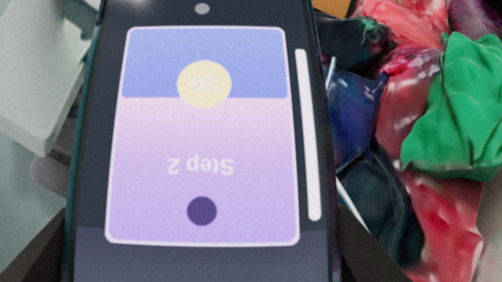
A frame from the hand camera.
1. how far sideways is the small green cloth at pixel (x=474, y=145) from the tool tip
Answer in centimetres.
19.2 cm right
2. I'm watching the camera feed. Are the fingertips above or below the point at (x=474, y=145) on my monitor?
below
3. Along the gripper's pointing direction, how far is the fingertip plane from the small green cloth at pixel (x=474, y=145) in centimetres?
around 9.1 cm
